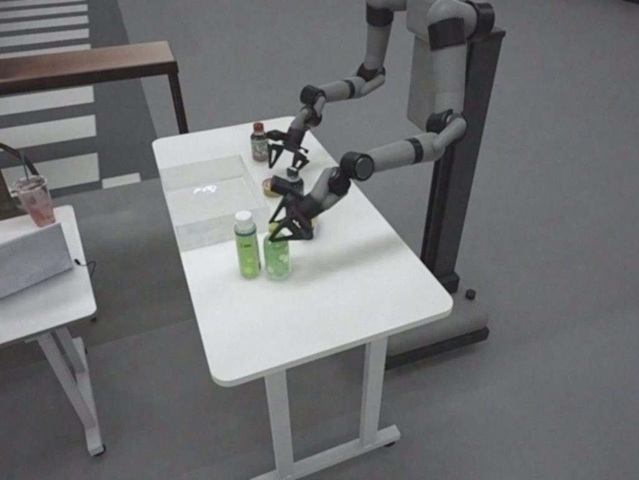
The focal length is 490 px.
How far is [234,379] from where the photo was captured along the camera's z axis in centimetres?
100.9

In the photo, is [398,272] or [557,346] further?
[557,346]

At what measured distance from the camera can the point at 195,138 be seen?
1.889 metres

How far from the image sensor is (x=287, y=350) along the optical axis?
1067 millimetres

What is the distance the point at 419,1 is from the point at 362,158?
1.859ft

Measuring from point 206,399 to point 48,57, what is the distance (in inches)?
66.90

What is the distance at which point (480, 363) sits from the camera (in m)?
1.999

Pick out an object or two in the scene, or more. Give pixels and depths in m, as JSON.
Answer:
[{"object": "iced tea", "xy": [40, 197], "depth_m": 1.547}, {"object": "laptop", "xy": [27, 256], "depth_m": 1.285}, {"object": "green bottle", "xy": [251, 267], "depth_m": 1.223}]

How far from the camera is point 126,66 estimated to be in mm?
2127

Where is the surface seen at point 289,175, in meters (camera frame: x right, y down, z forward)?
(-0.088, -0.188, 1.423)

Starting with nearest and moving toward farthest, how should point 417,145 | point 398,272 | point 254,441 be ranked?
point 417,145 < point 398,272 < point 254,441

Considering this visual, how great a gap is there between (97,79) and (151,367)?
49.02 inches

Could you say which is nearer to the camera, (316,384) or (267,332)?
(267,332)

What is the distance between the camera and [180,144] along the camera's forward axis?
184.9cm

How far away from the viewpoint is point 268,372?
3.405 ft

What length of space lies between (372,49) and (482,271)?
132.0cm

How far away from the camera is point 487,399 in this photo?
1.868 m

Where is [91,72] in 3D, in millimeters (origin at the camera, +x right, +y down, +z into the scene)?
(-971, -711, 2084)
